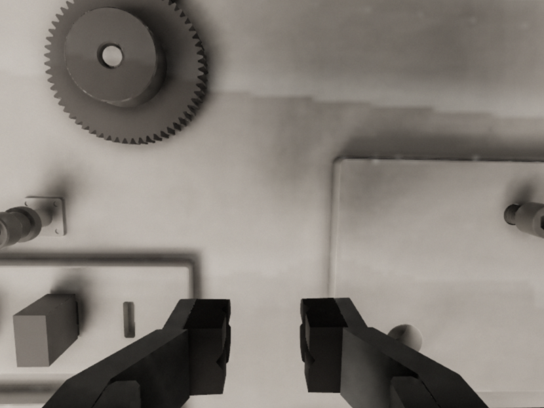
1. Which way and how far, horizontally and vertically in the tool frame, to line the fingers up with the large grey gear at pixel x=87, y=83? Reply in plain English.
The in-plane displacement from the gripper axis to the large grey gear at pixel x=87, y=83 amounts to 6.4 centimetres to the left and 7.6 centimetres up.
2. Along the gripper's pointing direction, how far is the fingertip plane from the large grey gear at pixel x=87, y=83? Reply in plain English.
Ignoring sideways offset, the large grey gear at pixel x=87, y=83 is ahead of the fingertips along the gripper's pointing direction by 2.5 centimetres.
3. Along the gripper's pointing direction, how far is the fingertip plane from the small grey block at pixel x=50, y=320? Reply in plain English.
Ignoring sideways offset, the small grey block at pixel x=50, y=320 is ahead of the fingertips along the gripper's pointing direction by 2.1 centimetres.
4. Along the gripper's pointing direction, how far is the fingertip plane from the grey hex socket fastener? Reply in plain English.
Ignoring sideways offset, the grey hex socket fastener is ahead of the fingertips along the gripper's pointing direction by 2.2 centimetres.
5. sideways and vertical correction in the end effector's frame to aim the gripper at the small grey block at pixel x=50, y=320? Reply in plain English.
The alignment correction needed for the small grey block at pixel x=50, y=320 in the tool frame is 8.3 centimetres to the left and 1.3 centimetres down.
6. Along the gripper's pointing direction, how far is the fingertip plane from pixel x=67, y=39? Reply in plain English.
Ignoring sideways offset, pixel x=67, y=39 is ahead of the fingertips along the gripper's pointing direction by 2.5 centimetres.
